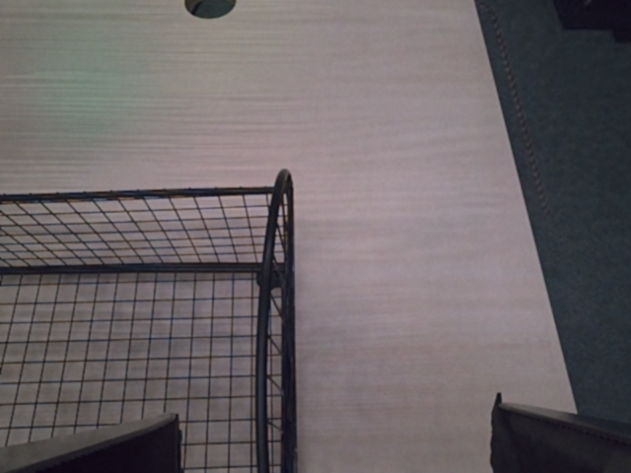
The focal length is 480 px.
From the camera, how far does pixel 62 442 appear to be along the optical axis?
2.10 inches

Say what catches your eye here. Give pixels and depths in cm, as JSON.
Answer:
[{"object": "black wire basket", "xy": [270, 272], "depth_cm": 15.5}]

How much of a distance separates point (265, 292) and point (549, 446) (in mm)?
100

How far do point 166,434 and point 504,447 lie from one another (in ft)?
0.181

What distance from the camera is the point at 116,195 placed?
239mm

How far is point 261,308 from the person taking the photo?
15.1cm

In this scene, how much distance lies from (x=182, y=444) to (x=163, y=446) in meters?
0.228

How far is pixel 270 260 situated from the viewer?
157 millimetres

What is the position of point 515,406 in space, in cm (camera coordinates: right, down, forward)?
(3.3, 2.8, 7.9)

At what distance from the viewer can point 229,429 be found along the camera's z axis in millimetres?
280

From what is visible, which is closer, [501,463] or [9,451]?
[9,451]

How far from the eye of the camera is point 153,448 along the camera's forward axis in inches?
2.69

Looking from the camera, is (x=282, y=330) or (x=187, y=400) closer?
(x=187, y=400)

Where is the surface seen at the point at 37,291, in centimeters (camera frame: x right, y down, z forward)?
(-18.3, 3.6, 31.5)

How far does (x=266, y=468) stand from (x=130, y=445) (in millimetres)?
87

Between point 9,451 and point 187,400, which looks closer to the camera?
point 9,451

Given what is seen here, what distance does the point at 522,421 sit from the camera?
73 millimetres

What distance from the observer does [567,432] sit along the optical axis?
0.201ft
